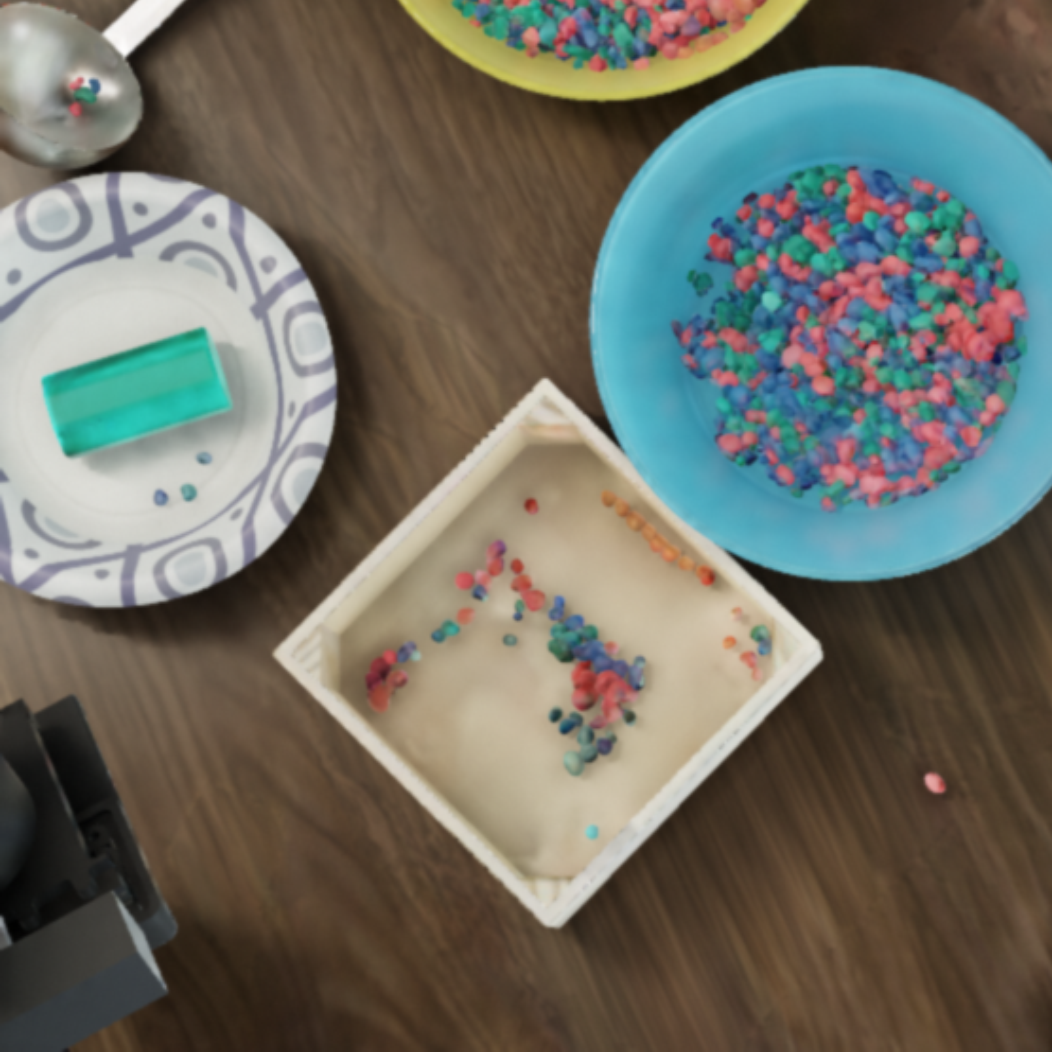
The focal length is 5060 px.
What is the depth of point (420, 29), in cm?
179.4
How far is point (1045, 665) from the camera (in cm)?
175.9
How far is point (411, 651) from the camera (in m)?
1.76
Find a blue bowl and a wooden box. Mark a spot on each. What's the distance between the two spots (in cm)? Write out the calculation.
Blue bowl: pixel (875, 127), depth ~ 174.7 cm
Wooden box: pixel (511, 753), depth ~ 175.5 cm
Gap across the image ~ 25.1 cm
Depth gap = 175.5 - 174.7 = 0.8 cm
Straight-line distance = sqrt(gap across the image**2 + depth gap**2) = sqrt(25.1**2 + 0.8**2) = 25.1 cm
